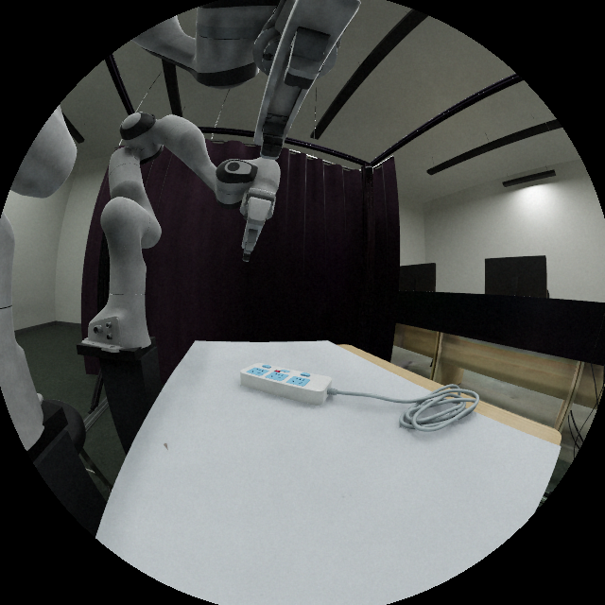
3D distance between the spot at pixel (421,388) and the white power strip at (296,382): 265 mm
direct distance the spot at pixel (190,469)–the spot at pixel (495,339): 1661 mm
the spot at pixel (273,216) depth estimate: 1659 mm
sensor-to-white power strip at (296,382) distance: 354 mm
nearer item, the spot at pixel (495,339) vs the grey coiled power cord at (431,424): the grey coiled power cord at (431,424)
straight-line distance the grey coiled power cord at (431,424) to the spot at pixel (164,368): 1757 mm
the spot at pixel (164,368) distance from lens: 1402 mm
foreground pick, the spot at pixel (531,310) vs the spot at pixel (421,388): the spot at pixel (421,388)
